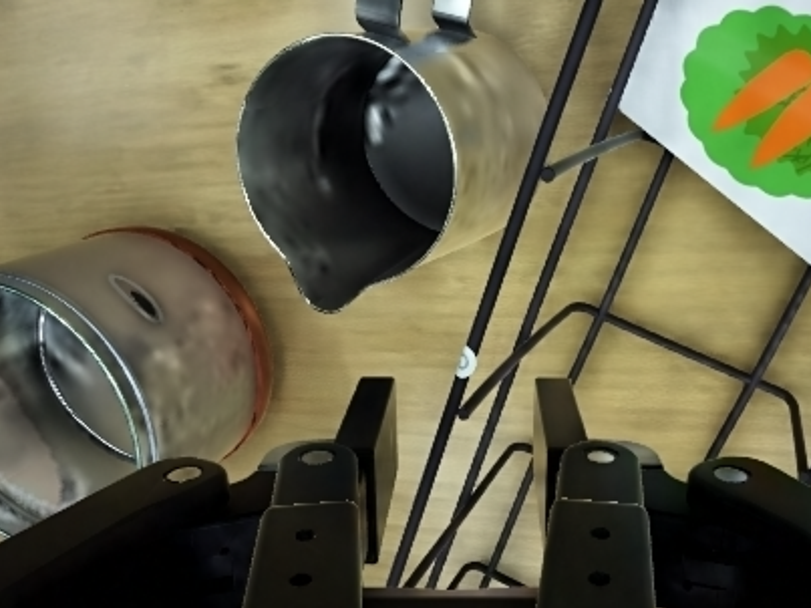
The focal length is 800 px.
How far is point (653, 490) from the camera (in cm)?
12.2
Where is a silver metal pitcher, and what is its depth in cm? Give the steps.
Position in the image: (439, 125)
Edge pixels: (247, 206), (527, 65)
Size in pixels = √((527 - 247)² + (206 - 65)²) = 313 px
Physical size ≈ 10.4 cm
Distance from the camera = focal length · physical size / size in pixels = 800 · 10.4 / 313 = 26.6 cm
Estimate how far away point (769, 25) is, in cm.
20.6
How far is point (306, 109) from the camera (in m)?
0.258
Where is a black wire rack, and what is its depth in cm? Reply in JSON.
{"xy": [584, 178], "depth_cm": 23.2}
